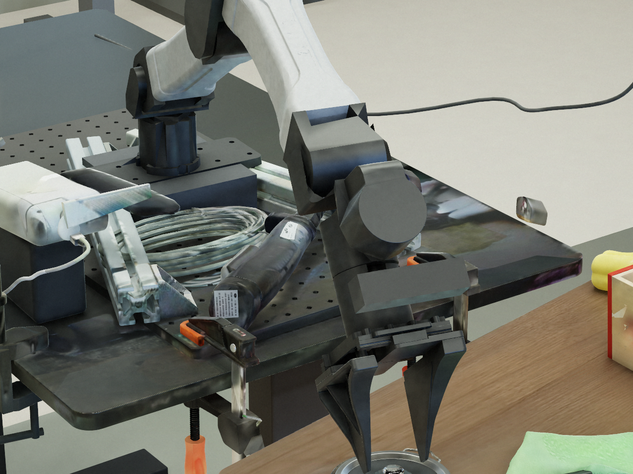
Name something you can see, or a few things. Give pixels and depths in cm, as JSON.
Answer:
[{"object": "black cylinder", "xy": [247, 270], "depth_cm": 194.8}, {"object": "white cable", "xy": [33, 275], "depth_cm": 190.0}]

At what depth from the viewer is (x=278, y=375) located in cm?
202.9

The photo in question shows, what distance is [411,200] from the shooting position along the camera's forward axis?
1.598 metres

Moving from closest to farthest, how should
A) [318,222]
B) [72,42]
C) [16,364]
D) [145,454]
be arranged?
[16,364], [318,222], [72,42], [145,454]

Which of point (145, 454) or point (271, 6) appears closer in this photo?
point (271, 6)

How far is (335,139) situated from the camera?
5.495 feet

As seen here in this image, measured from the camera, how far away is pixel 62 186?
1953 mm

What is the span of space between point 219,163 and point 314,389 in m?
0.289

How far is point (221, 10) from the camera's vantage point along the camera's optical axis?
71.74 inches

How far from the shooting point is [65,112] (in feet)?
8.234

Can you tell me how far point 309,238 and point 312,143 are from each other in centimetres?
38.6

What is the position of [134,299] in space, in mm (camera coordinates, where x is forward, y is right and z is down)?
(1943, -174, 61)

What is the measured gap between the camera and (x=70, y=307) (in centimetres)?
198.4

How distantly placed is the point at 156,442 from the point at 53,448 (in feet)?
0.537

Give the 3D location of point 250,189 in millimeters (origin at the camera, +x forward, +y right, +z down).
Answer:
(2177, -70, -51)

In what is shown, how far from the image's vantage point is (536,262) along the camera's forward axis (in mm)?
2104

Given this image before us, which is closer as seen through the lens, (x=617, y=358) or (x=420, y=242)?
(x=617, y=358)

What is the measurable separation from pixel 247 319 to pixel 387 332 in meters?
0.348
